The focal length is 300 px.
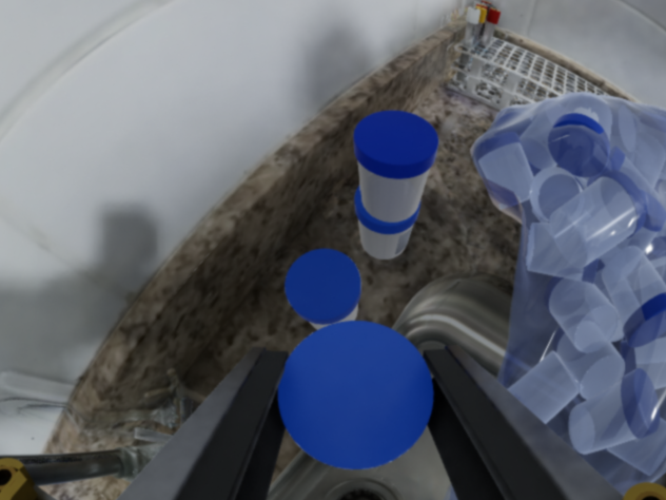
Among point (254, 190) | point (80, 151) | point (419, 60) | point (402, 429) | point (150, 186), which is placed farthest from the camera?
point (419, 60)

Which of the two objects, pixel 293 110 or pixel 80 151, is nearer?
pixel 80 151

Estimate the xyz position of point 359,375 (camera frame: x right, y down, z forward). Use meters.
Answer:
(0.008, 0.036, 0.080)

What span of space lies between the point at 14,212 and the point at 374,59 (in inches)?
11.43

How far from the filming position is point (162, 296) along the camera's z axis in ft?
0.532

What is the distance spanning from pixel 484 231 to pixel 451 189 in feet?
0.172

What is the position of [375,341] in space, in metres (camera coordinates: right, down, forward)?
(0.013, 0.027, 0.086)

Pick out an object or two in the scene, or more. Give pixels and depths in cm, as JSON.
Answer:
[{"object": "white tube rack", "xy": [476, 80], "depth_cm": 30.9}, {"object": "blue-lidded specimen cup", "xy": [386, 203], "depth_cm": 16.8}]

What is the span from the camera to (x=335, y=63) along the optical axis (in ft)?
0.668

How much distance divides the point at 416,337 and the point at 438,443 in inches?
12.17

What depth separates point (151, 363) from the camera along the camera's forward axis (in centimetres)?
16.7

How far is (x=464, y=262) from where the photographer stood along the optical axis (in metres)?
0.230

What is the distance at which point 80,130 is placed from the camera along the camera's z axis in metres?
0.088

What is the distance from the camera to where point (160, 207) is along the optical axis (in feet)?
0.491

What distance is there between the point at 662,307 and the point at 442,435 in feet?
0.529

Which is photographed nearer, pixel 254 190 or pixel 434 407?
pixel 434 407

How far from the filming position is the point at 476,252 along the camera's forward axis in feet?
0.764

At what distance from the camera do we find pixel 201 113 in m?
0.140
